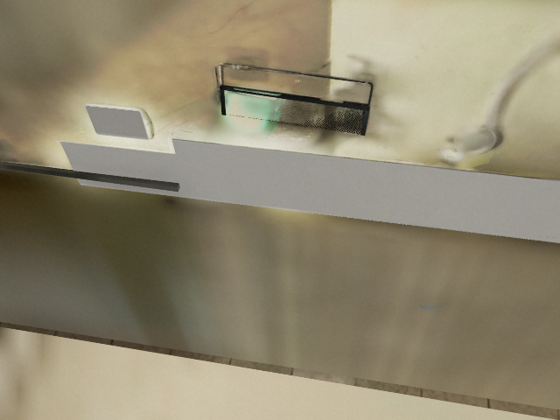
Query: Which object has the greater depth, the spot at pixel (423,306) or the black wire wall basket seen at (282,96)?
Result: spot at pixel (423,306)
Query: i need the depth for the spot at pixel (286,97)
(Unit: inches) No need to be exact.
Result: 38
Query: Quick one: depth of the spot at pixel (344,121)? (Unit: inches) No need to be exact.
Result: 39
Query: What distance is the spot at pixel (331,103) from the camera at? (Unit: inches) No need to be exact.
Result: 38
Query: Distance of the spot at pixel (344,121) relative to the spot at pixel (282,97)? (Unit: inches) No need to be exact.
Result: 5
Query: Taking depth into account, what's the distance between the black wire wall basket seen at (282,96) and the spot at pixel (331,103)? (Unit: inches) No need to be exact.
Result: 3
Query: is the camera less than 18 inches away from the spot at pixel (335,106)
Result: no
